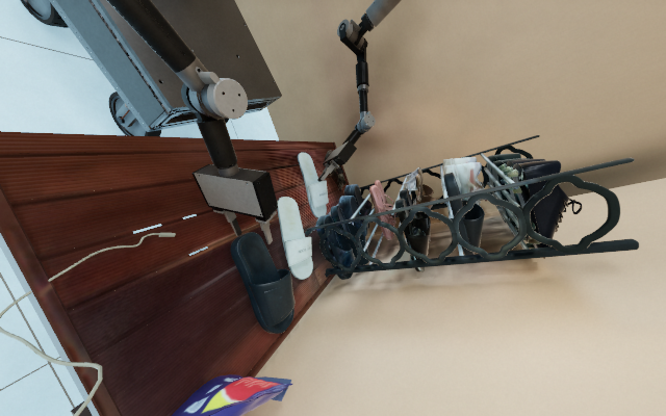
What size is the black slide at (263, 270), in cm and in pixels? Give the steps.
Physical size ≈ 27.8 cm
Edges: (248, 232), (287, 329)
Size in pixels = sqrt((287 - 248)^2 + (329 - 232)^2) = 105 px
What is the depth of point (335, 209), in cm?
84.1
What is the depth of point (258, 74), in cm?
81.3
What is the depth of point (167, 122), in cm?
58.4
